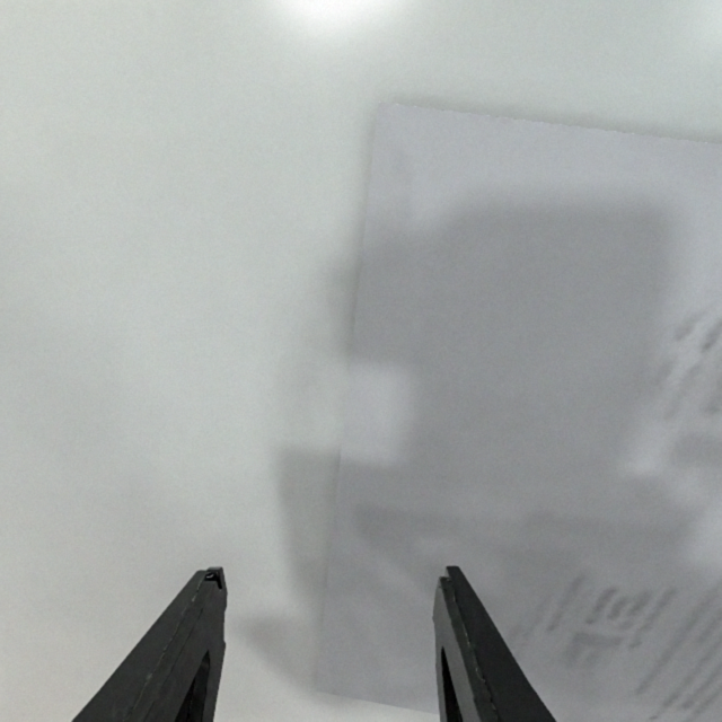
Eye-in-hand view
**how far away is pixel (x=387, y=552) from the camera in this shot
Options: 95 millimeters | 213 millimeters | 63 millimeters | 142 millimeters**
142 millimeters

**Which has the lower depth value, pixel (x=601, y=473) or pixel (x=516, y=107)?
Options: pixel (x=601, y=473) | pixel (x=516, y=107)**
pixel (x=516, y=107)

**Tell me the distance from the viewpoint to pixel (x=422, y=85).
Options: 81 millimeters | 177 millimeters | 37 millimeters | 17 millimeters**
81 millimeters

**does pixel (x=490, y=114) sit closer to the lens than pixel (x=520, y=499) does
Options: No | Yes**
Yes

